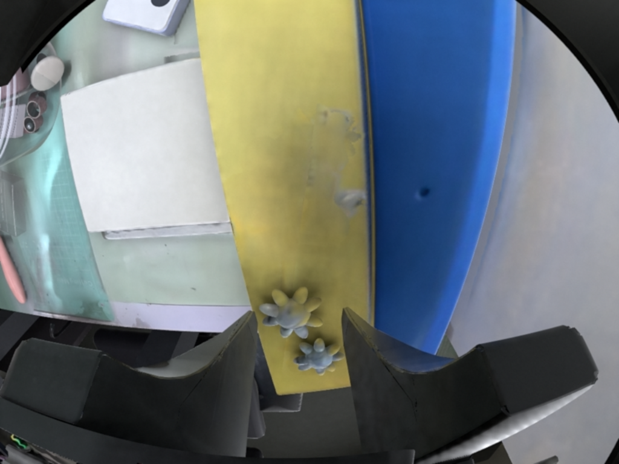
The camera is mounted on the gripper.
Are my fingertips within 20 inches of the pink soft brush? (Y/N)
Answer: Y
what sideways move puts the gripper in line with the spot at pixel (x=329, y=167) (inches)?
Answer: right by 0.6
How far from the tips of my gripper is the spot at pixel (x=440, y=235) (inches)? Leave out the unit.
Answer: 2.9
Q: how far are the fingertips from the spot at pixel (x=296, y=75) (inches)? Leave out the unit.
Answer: 3.9
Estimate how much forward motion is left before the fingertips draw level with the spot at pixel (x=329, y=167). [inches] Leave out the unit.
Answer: 1.1
